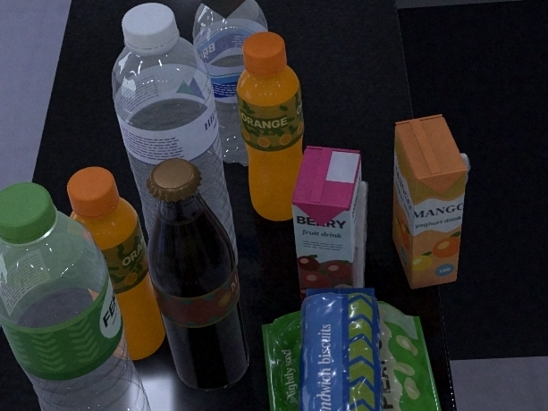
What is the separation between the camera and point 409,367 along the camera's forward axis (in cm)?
67.9

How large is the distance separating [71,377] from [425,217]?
256 millimetres

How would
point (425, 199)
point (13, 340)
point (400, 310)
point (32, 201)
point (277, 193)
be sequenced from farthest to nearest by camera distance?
point (277, 193), point (400, 310), point (425, 199), point (13, 340), point (32, 201)

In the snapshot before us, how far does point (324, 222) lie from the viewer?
25.82 inches

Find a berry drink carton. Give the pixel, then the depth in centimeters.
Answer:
(335,210), 64.4 centimeters

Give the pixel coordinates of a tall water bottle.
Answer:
(84, 319)

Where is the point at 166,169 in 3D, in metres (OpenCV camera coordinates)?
(-0.060, -0.020, 0.575)

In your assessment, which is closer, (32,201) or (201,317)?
(32,201)

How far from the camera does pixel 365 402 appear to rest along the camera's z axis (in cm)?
60.6

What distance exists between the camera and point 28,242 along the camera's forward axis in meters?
0.506

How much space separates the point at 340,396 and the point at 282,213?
0.674 feet

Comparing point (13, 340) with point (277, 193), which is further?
point (277, 193)

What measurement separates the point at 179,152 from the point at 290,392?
0.170 m

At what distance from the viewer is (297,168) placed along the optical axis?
29.88 inches

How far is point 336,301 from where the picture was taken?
2.145 feet

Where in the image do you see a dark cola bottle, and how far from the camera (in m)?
[195, 344], 0.651 m

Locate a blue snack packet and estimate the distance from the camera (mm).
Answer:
(333,369), 620 mm

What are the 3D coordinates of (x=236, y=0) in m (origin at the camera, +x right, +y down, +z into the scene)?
(-0.026, -0.139, 0.692)

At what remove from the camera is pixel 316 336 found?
63.8 centimetres

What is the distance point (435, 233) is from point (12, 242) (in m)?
0.305

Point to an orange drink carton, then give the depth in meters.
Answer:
[425,244], 0.704 meters

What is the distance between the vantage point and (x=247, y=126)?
2.372 feet
